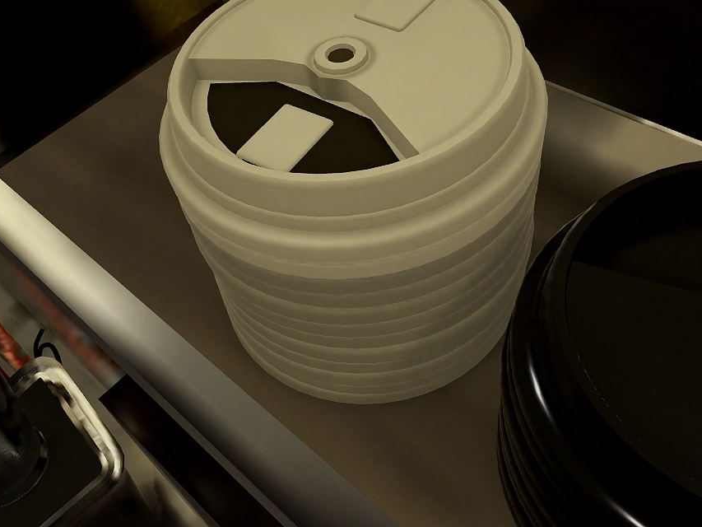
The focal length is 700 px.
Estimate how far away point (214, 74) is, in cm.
17.0
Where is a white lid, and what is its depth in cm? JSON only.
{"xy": [441, 118], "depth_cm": 14.2}
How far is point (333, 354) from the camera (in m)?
0.17
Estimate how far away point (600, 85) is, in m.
0.26
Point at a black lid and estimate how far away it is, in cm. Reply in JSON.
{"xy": [541, 482], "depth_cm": 13.7}
